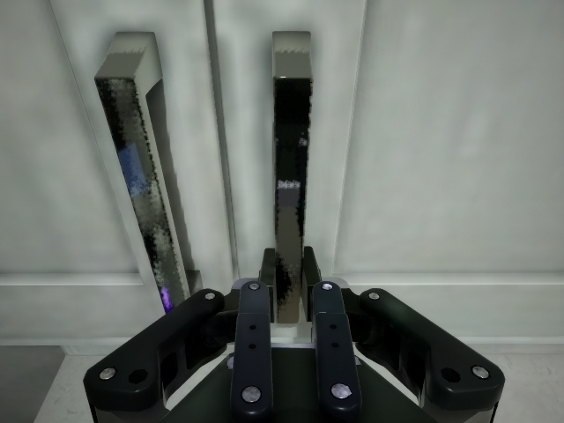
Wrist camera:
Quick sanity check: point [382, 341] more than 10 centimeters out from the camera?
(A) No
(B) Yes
B
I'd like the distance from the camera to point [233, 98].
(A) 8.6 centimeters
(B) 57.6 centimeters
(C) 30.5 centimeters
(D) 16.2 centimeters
D
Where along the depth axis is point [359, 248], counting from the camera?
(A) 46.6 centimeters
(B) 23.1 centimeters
B
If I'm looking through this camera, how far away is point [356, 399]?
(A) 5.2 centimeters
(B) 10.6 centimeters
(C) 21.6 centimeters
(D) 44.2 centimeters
B
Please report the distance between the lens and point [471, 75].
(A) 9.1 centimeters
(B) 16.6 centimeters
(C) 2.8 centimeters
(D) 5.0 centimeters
B
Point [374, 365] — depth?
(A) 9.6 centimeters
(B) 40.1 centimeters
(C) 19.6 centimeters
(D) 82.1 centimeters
D
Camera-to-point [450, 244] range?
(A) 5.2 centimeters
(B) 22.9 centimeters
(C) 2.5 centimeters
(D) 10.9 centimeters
B
